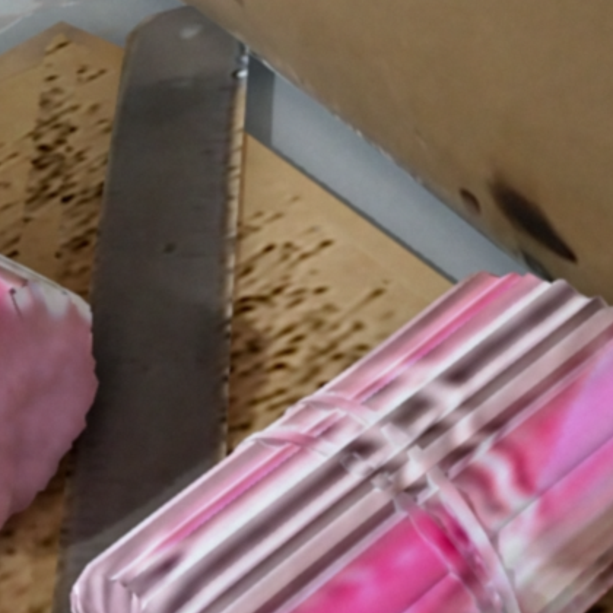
I want to know how far the surface at 59,533 is from the camera.
A. 9.4 centimetres
B. 18.3 centimetres
B
How far into the scene is the surface at 495,607, counting from the camera?
A. 13.5 centimetres
B. 7.7 centimetres
A
How far is the surface at 482,3 from the surface at 552,602?
A. 20.8 centimetres
B. 13.5 centimetres
C. 8.7 centimetres
C
